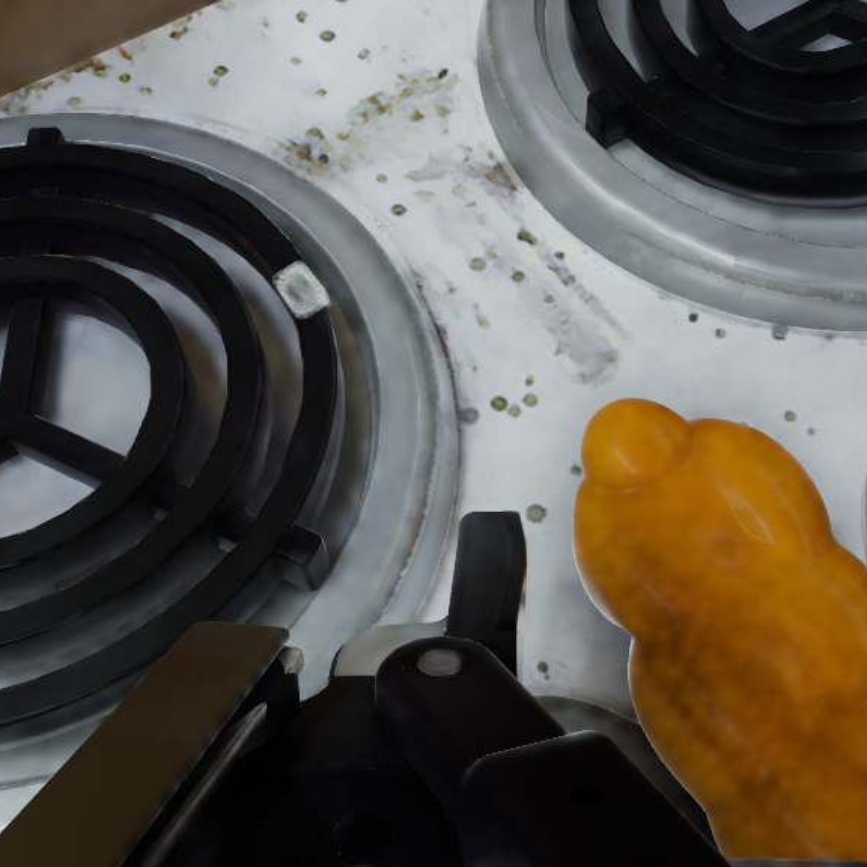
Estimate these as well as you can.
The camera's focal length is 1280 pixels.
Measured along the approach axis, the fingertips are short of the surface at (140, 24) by 0.111 meters.
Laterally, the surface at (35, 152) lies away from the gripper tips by 0.111 meters to the left.
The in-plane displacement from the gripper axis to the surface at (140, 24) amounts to 0.104 meters to the left and 0.065 meters up.
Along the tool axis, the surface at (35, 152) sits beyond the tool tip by 0.066 meters.
